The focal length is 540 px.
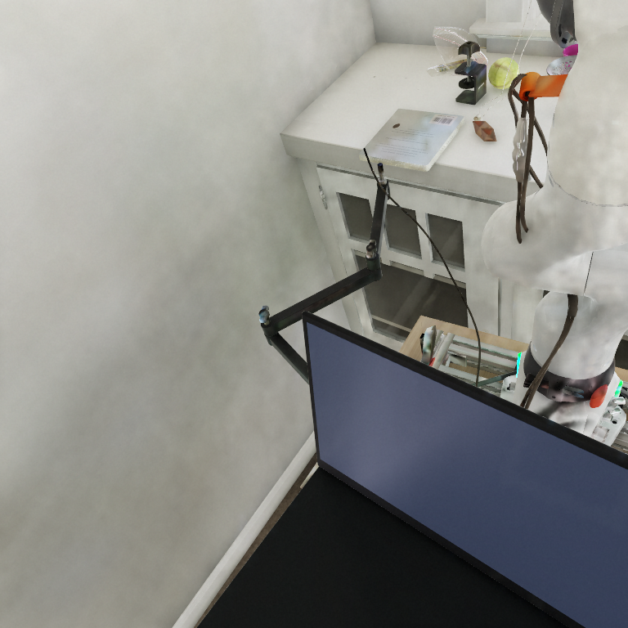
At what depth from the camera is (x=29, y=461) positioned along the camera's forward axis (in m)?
1.031

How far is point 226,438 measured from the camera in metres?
1.508

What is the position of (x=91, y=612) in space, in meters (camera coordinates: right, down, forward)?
(-0.532, 0.713, 1.289)

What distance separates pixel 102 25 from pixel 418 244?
82.7cm

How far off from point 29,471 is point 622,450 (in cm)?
105.3

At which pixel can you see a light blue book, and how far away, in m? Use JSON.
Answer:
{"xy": [432, 132], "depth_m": 1.134}

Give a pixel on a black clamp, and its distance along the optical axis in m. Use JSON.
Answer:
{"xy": [479, 73], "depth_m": 1.146}

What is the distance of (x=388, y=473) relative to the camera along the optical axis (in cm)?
59.1

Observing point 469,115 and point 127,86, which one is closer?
point 127,86

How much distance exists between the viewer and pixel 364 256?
1536 millimetres

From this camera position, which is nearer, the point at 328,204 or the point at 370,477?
the point at 370,477

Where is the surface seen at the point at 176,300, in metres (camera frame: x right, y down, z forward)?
(-0.307, -0.030, 1.204)

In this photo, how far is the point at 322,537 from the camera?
0.636m

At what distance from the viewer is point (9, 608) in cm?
109.6

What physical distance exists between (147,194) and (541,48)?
950mm

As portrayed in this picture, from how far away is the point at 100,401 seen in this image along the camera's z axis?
3.676 ft

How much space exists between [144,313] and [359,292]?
28.84 inches

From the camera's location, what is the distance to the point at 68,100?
0.884 meters

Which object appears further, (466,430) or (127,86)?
(127,86)
